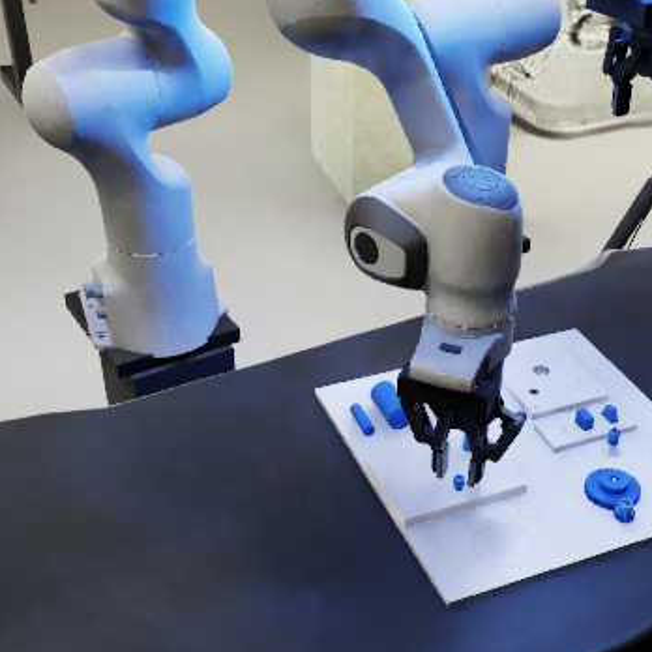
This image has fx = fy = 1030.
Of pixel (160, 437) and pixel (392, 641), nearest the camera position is pixel (392, 641).
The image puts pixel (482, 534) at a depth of 42.4 inches.
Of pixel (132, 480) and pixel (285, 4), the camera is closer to pixel (285, 4).
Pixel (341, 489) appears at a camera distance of 45.3 inches.
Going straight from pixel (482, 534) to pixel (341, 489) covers 6.7 inches.
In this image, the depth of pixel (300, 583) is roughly 40.7 inches.
